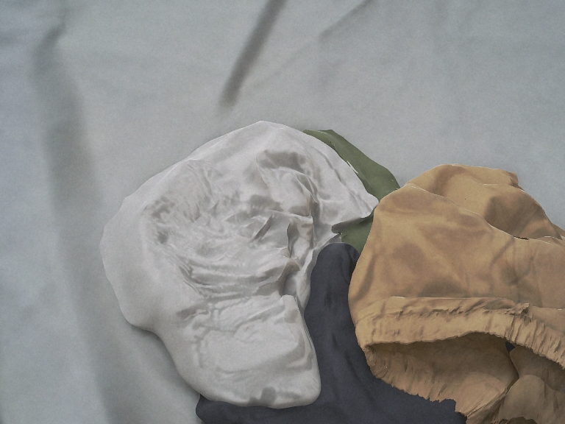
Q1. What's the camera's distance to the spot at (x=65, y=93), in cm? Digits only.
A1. 83.7

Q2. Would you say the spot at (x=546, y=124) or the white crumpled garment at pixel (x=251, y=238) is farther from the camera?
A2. spot at (x=546, y=124)

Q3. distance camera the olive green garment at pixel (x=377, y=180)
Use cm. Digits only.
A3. 81.6

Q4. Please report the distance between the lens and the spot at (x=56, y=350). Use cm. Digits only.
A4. 67.6

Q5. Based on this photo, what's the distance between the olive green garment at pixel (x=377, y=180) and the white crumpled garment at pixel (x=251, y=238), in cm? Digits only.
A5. 18.2

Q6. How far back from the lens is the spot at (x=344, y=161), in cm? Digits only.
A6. 80.8

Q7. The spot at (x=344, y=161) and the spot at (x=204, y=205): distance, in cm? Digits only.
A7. 17.4

